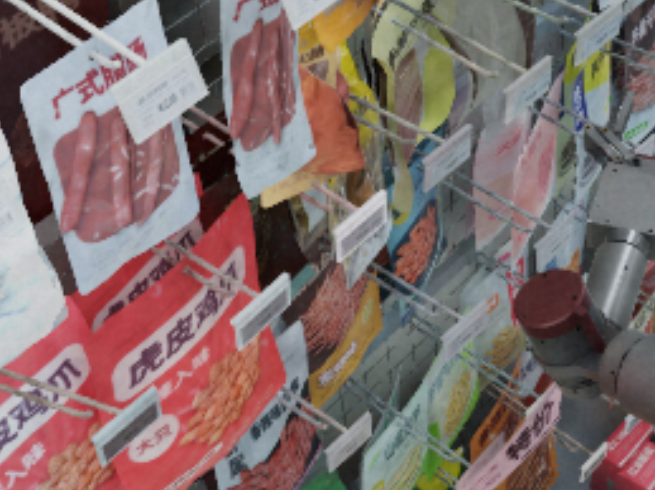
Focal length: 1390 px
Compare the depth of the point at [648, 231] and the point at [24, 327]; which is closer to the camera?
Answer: The point at [24, 327].
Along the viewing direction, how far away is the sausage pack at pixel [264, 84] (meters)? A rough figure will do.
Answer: Approximately 1.0m.
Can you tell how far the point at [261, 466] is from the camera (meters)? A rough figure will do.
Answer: Approximately 1.6m.
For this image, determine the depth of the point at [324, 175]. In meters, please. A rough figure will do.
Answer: Approximately 1.2m.
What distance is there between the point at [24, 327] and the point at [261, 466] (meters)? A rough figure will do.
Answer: Approximately 0.6m.
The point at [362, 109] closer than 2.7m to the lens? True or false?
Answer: True.
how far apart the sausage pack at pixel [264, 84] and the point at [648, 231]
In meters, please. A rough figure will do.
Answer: Approximately 0.4m.
